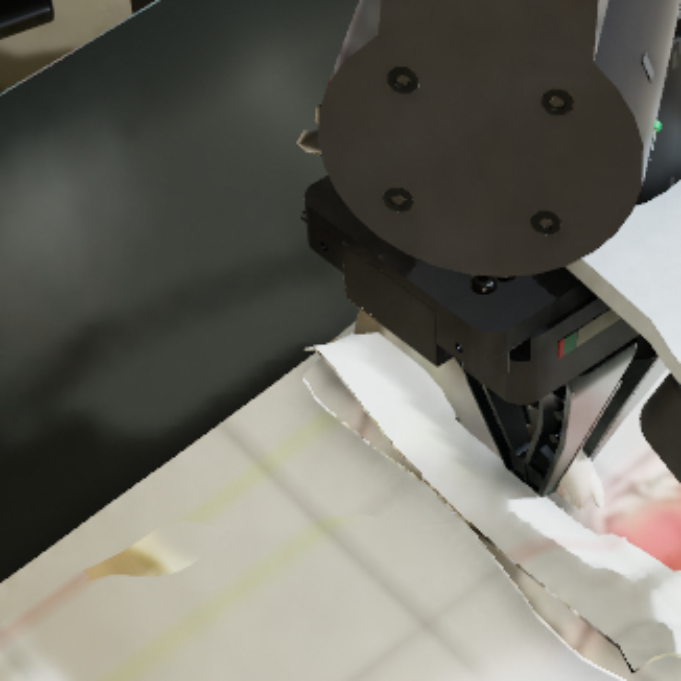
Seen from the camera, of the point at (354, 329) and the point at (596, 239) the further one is the point at (354, 329).
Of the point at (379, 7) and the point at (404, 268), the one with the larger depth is the point at (404, 268).
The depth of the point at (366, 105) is forty centimetres.
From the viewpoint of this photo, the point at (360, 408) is sixty-one centimetres away.
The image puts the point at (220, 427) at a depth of sixty-two centimetres.
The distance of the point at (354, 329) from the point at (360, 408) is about three centimetres.
